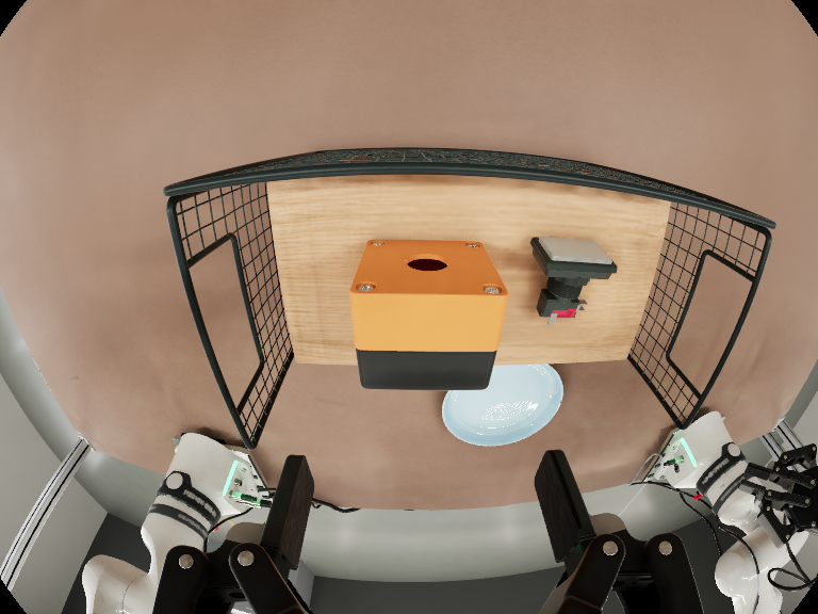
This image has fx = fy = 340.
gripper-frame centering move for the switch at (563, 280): Right 9.0 cm; up 3.2 cm
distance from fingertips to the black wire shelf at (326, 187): 15.9 cm
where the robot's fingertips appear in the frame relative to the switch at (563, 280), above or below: Below
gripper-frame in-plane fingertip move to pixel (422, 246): Right 0.2 cm; up 4.7 cm
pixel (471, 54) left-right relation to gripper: Right
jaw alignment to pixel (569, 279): Right 9.3 cm; up 3.3 cm
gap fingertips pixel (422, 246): 11.8 cm
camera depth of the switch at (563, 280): 19.5 cm
